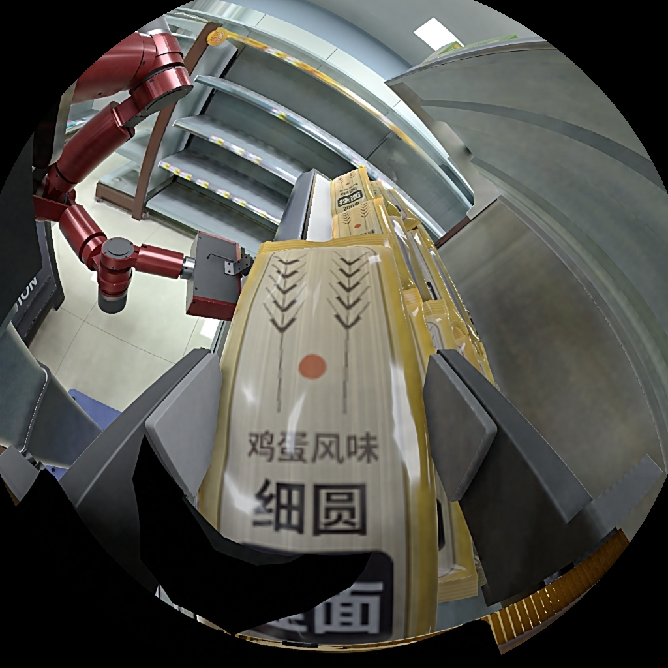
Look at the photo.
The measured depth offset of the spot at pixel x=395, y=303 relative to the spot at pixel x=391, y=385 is 22 millimetres.
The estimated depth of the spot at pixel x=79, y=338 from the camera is 759 millimetres.
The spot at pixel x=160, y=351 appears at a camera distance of 1052 millimetres.
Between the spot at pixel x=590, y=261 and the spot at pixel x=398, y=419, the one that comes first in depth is the spot at pixel x=398, y=419.
